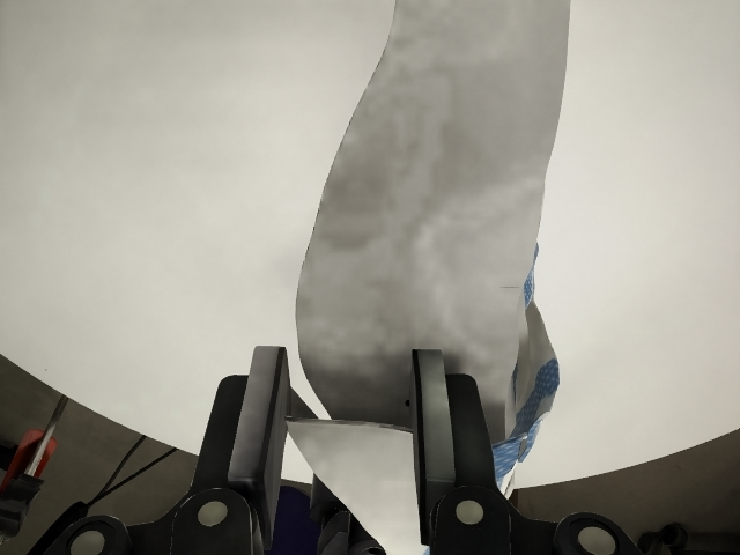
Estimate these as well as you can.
**Depth check: which is nearer the camera, the spot at (x=143, y=183) or the spot at (x=394, y=22)?
(A) the spot at (x=394, y=22)
(B) the spot at (x=143, y=183)**
(A) the spot at (x=394, y=22)

**Depth check: which is nearer the camera, the spot at (x=601, y=451) or the spot at (x=452, y=257)?
(A) the spot at (x=452, y=257)
(B) the spot at (x=601, y=451)**
(A) the spot at (x=452, y=257)

**Depth check: which is nearer the camera, the spot at (x=183, y=550) or the spot at (x=718, y=127)?
(A) the spot at (x=718, y=127)
(B) the spot at (x=183, y=550)**
(B) the spot at (x=183, y=550)

**How far off is the spot at (x=81, y=254) from whoever took this picture?
(A) 52.3 centimeters
(B) 13.7 centimeters
(C) 26.8 centimeters
(D) 7.0 centimeters**
(A) 52.3 centimeters

